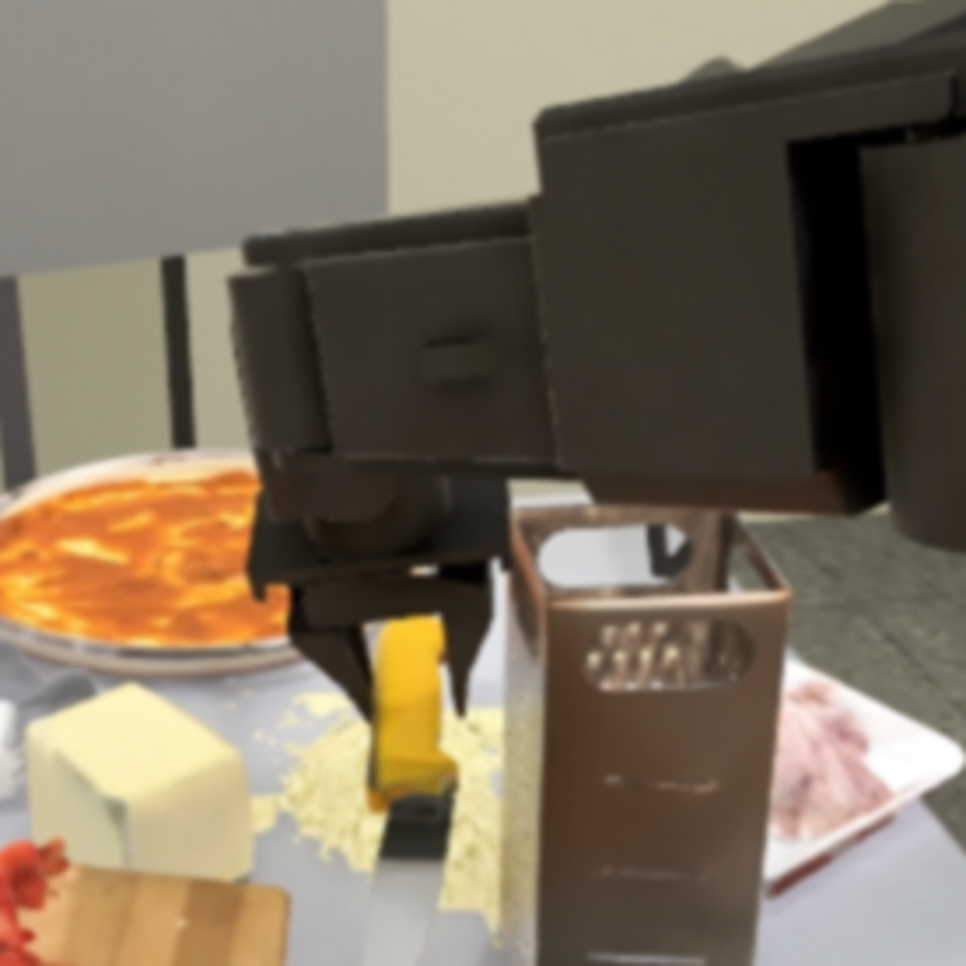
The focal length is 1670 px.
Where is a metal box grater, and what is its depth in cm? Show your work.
Location: (638, 859)
Edge pixels: (504, 755), (773, 770)
Size in the image = sqrt((773 - 504)^2 + (770 - 755)^2) = 269 px
True size ≈ 12.1 cm
Depth = focal length * true size / size in the image = 1670 * 12.1 / 269 = 75.1 cm
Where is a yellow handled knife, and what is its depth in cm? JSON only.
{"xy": [411, 792], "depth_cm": 65.6}
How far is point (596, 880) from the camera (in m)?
0.695
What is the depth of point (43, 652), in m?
1.063
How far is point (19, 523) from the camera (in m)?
1.248
